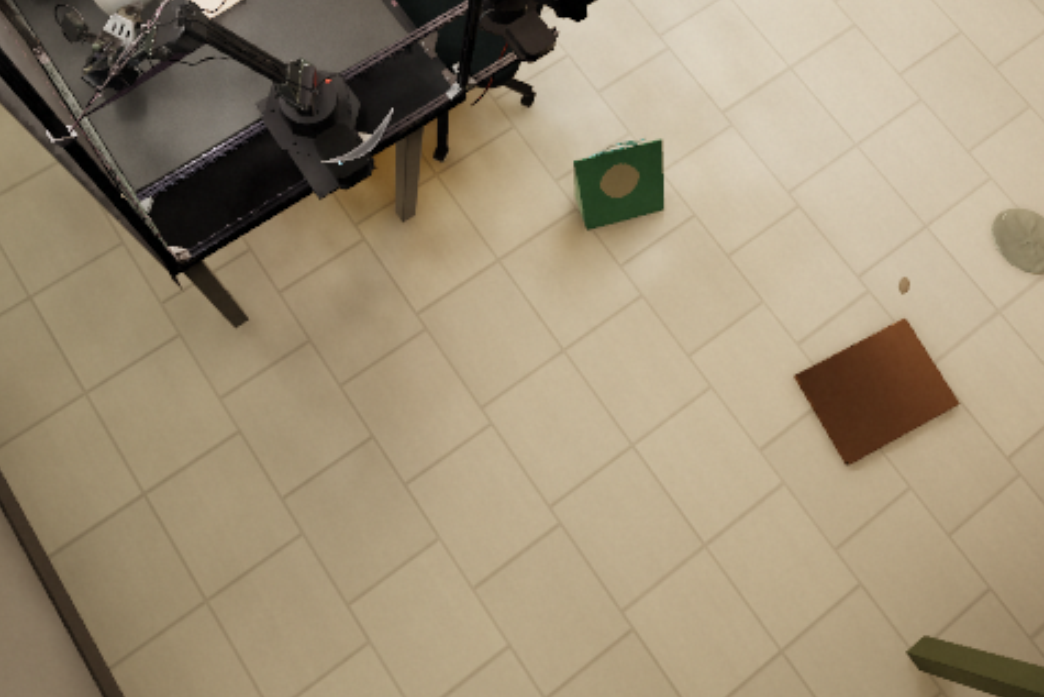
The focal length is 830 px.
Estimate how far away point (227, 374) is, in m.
2.464
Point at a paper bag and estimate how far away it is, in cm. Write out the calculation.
Location: (598, 185)
Edges: (573, 194), (663, 170)
Size in pixels = √((663 - 573)² + (194 - 170)²) = 93 px
Real size ≈ 27.9 cm
Depth = focal length · real size / size in pixels = 830 · 27.9 / 93 = 249.0 cm
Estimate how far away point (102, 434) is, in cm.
239.6
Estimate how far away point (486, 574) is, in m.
2.354
